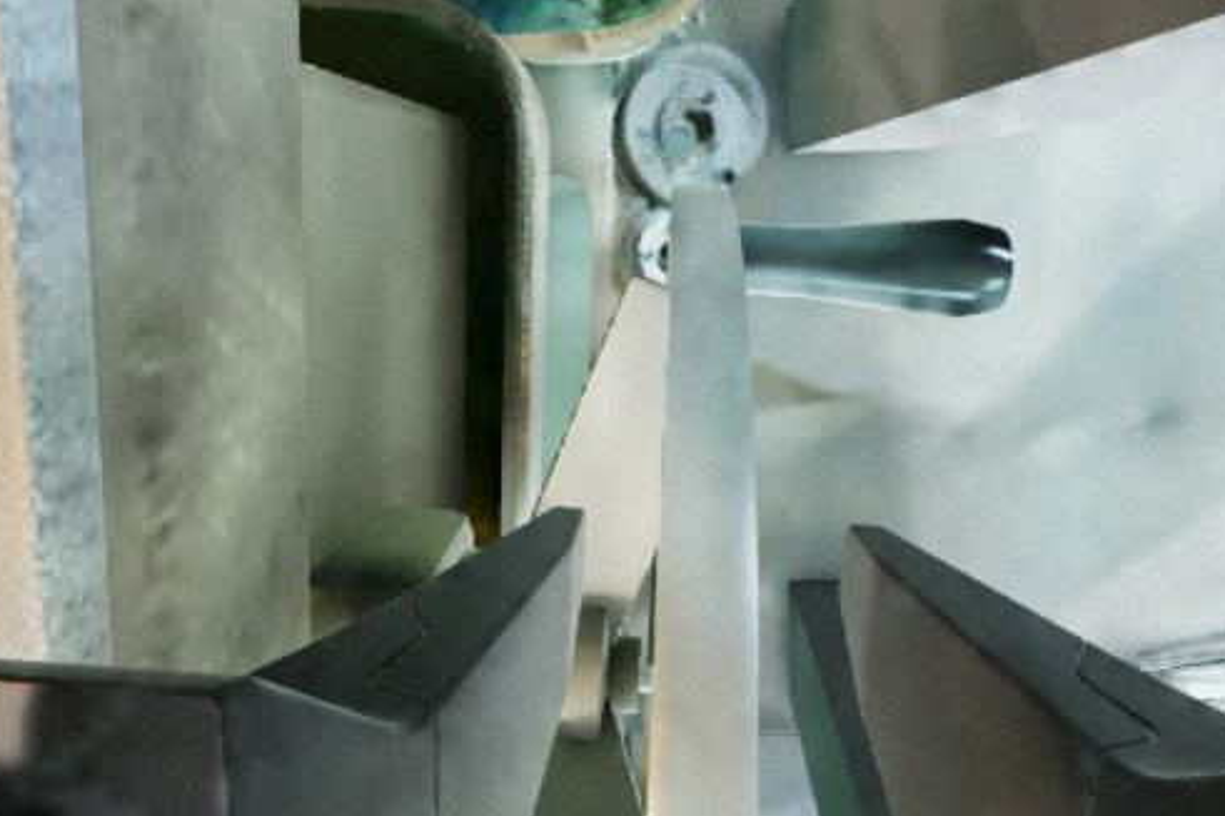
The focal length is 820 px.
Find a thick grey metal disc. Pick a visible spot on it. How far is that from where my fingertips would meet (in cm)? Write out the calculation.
Where the fingertips would meet: pixel (712, 558), depth ≈ 10.5 cm
Thick grey metal disc: pixel (669, 93), depth ≈ 76.3 cm
Ahead = object depth - fingertip depth = 76.3 - 10.5 = 65.8 cm
Right of the fingertips ≈ 1.8 cm
Down from the fingertips ≈ -23.8 cm
Distance = √(ahead² + right² + down²) = √(65.8² + 1.8² + (-23.8)²) = 70.0 cm
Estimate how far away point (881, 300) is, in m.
0.217
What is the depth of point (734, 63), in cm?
82.2
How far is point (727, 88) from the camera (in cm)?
76.3
